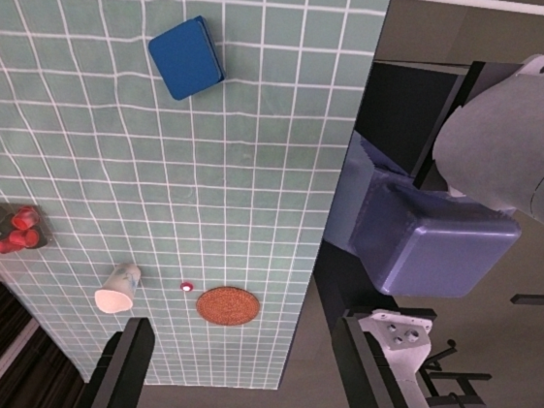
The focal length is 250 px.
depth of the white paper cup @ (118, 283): 427 mm
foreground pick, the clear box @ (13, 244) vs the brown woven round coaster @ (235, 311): the clear box
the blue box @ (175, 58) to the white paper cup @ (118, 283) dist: 391 mm
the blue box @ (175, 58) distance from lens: 271 mm
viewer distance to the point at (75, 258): 464 mm
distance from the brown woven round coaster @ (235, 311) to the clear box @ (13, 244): 447 mm
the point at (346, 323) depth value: 105 mm
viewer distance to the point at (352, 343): 97 mm
